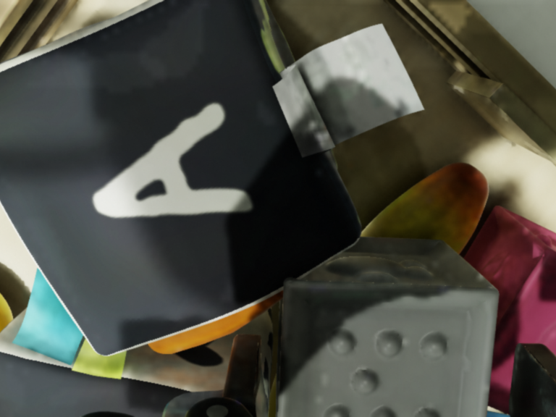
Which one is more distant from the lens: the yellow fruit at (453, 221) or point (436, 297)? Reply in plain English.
the yellow fruit at (453, 221)
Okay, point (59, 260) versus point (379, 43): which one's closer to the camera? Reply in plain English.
Point (379, 43), I think.
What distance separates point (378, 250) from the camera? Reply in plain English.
Maybe 0.201 meters.
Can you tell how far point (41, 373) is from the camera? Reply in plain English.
That's 0.169 meters.
